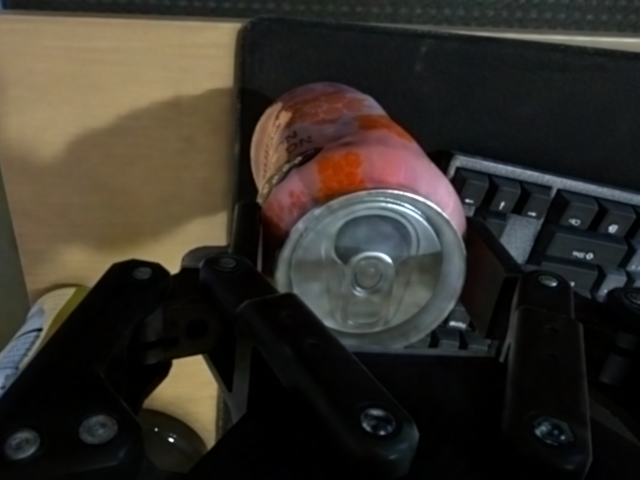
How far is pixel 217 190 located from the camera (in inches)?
12.62

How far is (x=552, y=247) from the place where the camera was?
0.317 m

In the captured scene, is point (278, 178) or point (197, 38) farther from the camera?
point (197, 38)

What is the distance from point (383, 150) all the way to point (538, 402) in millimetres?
82

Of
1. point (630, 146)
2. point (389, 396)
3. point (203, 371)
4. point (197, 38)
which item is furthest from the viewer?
point (203, 371)

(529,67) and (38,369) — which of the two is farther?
(529,67)

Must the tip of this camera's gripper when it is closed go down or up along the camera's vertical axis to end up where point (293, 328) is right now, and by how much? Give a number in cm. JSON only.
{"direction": "down", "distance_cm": 1.9}

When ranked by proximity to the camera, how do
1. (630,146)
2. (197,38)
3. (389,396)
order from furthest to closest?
(630,146) → (197,38) → (389,396)

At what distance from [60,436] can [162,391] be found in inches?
13.30

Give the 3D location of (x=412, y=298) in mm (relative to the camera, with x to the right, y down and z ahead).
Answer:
(27, 17, 158)

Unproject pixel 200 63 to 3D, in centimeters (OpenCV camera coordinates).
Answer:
(-6.5, -9.6, 28.6)

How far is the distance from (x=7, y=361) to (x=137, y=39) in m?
0.182

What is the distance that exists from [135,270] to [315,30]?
0.207 meters

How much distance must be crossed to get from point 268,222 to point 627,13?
115.7 centimetres

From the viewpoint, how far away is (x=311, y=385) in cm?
8.1

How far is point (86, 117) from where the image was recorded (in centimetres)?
29.4

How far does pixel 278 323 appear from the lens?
0.094 m

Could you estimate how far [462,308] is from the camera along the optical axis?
0.326 meters

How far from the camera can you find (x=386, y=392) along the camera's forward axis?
81 millimetres

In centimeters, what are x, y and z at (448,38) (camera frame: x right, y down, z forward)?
(6.8, -10.7, 28.6)

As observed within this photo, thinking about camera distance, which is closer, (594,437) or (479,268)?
(594,437)

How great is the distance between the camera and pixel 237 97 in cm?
29.1

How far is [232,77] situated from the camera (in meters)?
0.291

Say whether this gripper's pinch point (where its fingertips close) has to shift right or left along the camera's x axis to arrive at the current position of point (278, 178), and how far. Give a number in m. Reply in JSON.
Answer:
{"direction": "left", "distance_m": 0.023}

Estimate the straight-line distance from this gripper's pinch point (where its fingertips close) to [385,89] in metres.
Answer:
0.147

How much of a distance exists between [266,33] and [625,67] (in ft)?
0.644

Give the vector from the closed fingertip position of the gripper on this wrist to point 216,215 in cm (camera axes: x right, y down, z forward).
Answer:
(-7.6, -1.2, 15.3)
